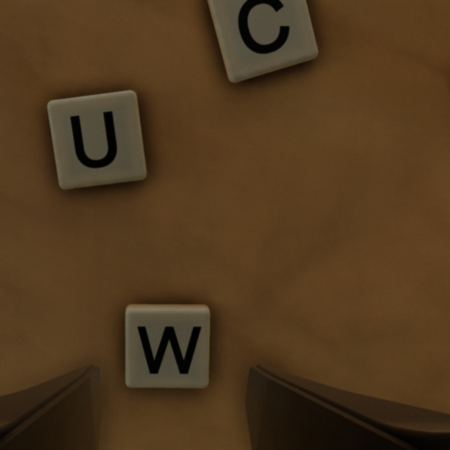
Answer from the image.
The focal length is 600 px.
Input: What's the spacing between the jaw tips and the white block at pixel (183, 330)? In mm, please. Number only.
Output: 15
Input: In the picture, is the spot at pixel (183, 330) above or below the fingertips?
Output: above
